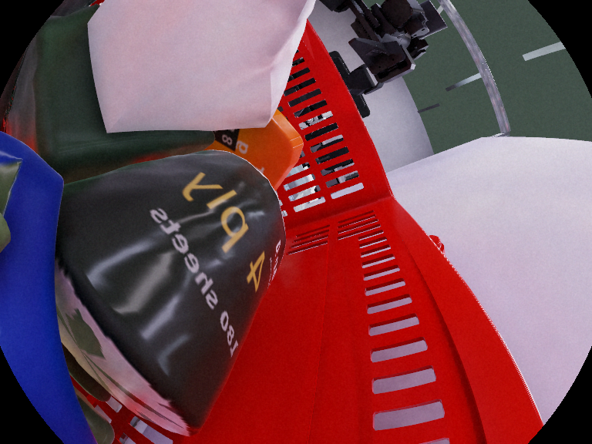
pixel (282,167) camera distance: 172 mm.
Euclidean distance pixel (237,317) to pixel (523,150): 704 mm.
estimated 3D distance, pixel (325,309) to pixel (282,167): 112 mm.
farthest of pixel (237,317) and pixel (523,150): Pixel (523,150).
depth to pixel (325,309): 114 mm.
pixel (520,196) depth (from camera): 209 mm.
pixel (398,223) distance to camera: 176 mm.
